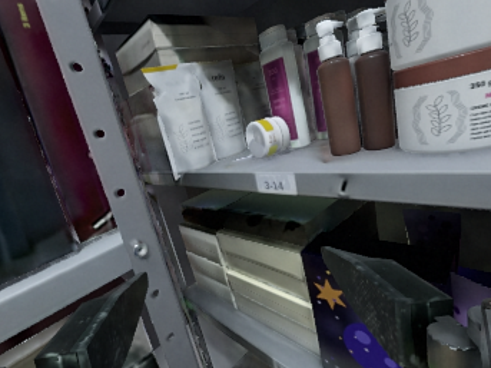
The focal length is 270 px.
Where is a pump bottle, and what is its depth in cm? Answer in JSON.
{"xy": [335, 106], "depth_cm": 31.3}
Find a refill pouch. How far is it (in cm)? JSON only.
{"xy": [189, 135], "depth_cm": 48.1}
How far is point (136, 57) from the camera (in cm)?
53.6
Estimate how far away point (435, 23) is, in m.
0.219
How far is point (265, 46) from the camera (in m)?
0.438
